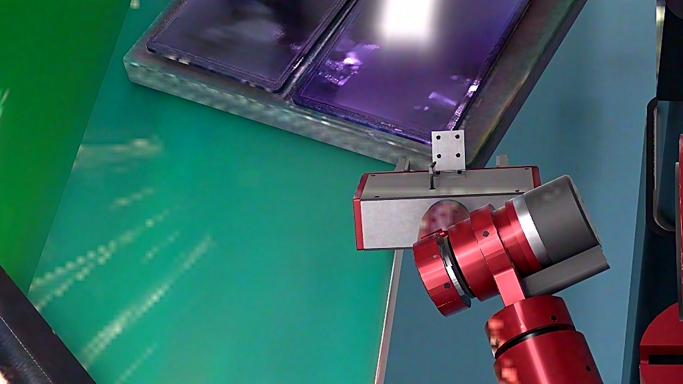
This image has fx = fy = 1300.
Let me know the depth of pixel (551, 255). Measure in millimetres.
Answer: Estimated at 869 millimeters.
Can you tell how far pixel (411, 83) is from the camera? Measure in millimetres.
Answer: Around 1234 millimeters.
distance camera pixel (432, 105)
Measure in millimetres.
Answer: Close to 1212 millimeters.
